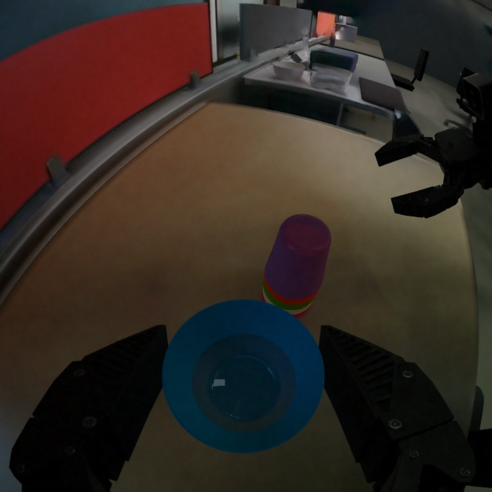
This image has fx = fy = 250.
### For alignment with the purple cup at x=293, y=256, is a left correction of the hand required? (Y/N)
N

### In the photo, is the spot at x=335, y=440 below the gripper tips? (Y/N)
Y

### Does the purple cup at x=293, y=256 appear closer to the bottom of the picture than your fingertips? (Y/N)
N

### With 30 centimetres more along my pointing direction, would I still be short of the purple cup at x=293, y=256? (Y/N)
N

